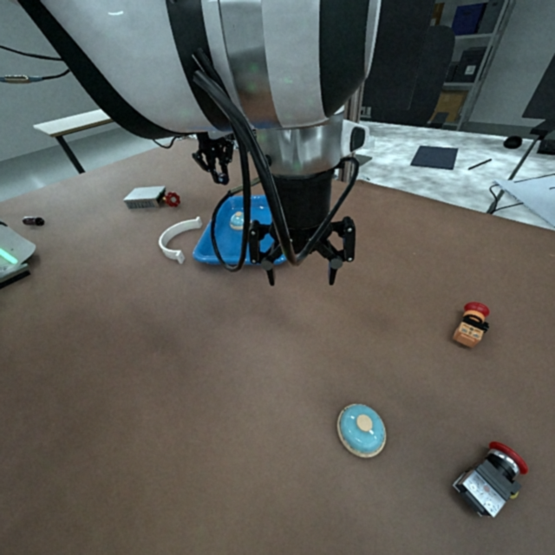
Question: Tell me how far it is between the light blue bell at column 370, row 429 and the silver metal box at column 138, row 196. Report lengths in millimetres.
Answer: 1011 millimetres.

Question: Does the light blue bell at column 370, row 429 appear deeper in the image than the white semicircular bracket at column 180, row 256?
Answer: No.

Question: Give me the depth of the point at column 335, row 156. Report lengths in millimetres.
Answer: 242 millimetres.

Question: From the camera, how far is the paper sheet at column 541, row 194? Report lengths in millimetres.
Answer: 734 millimetres.

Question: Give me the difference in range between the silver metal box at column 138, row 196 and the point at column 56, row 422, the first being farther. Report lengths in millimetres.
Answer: 504 millimetres.

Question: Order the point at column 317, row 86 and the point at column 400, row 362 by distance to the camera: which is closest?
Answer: The point at column 317, row 86.

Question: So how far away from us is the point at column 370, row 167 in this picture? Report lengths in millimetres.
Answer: 1003 millimetres.

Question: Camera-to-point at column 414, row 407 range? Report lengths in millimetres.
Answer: 375 millimetres.

